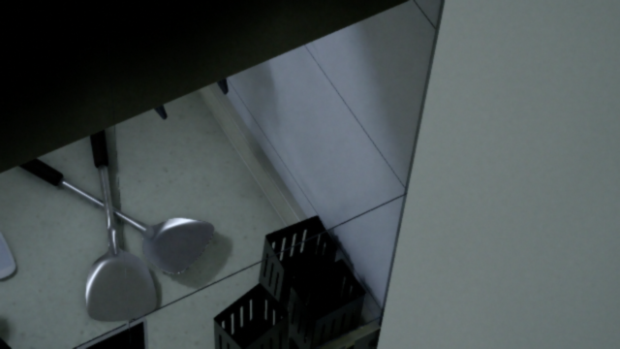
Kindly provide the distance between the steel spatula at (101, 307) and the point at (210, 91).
I get 1.2 feet.
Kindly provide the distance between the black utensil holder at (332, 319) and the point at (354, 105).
I get 1.1 feet.
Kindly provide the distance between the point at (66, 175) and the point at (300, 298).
I get 1.5 feet.
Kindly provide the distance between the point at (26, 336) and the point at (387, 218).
I get 1.8 feet.
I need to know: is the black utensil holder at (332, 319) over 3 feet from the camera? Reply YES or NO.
YES
